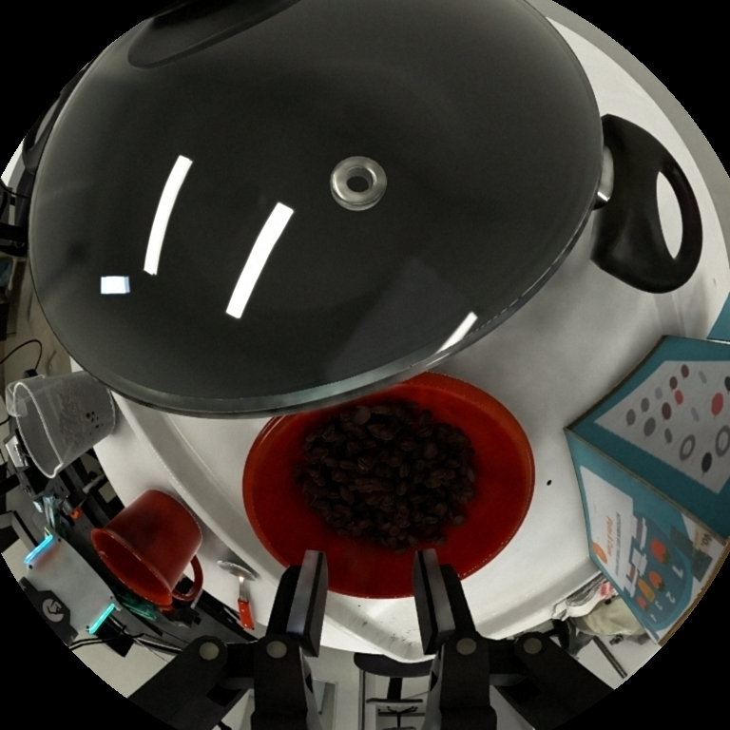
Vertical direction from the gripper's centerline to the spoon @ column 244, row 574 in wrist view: down
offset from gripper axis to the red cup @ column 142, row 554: left 17.1 centimetres; down 7.5 centimetres
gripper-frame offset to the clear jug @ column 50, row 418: left 23.1 centimetres; up 3.2 centimetres; forward 2.7 centimetres
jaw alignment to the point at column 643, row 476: right 15.4 centimetres; up 1.2 centimetres
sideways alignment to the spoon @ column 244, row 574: left 12.8 centimetres
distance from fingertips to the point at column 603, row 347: 22.3 centimetres
